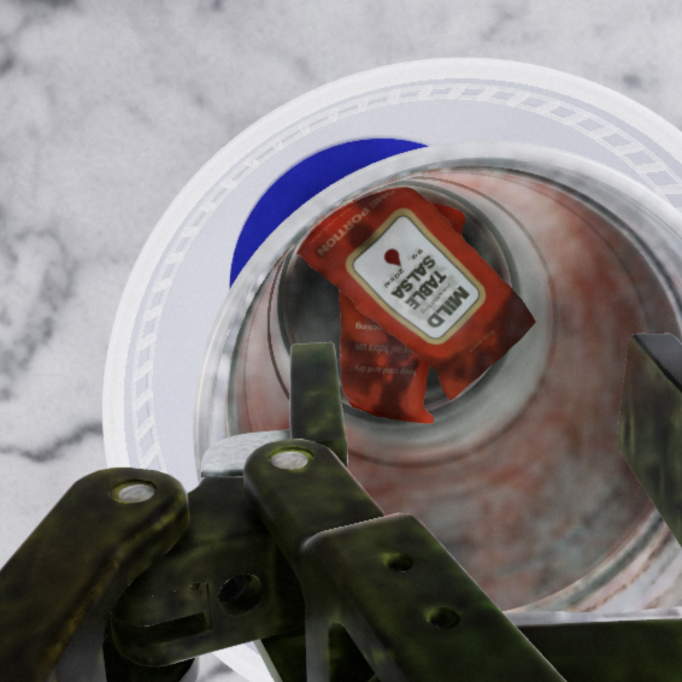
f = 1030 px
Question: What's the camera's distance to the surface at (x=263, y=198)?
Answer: 0.283 meters

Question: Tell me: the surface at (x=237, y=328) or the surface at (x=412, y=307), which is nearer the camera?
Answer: the surface at (x=237, y=328)

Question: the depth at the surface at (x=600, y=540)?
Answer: 0.207 meters

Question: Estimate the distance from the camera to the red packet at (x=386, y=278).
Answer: 0.269 meters

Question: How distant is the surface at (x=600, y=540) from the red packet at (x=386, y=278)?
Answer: 0.093 meters

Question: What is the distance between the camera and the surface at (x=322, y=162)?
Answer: 0.282 meters

